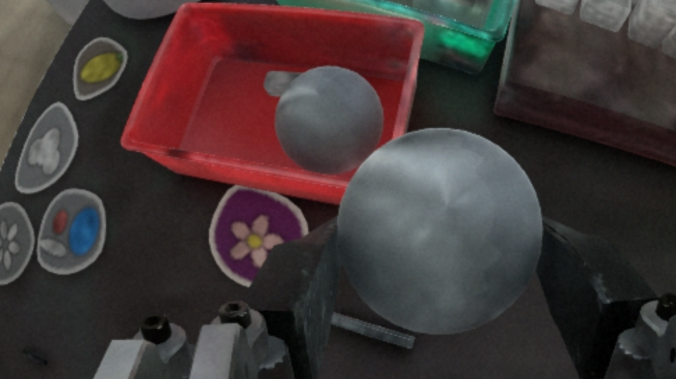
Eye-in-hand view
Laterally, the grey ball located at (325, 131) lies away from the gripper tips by 5 cm to the left.
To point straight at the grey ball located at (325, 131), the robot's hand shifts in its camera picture up.
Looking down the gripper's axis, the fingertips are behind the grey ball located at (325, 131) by 7 cm.
